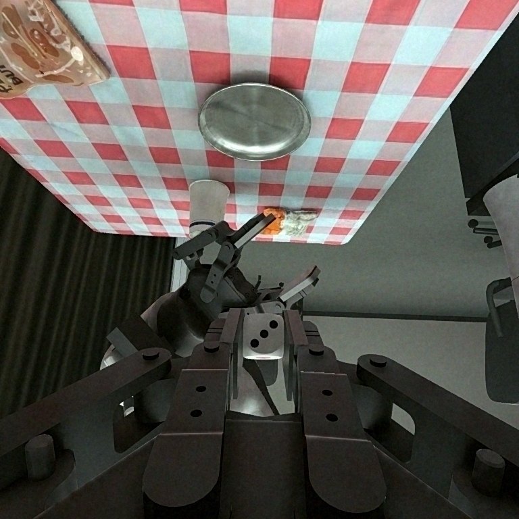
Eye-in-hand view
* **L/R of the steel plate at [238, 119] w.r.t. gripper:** left
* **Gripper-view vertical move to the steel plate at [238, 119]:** up
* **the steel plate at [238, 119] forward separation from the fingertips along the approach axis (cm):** 32.1
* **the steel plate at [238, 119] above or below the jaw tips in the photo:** above
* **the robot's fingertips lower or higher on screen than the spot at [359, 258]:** lower
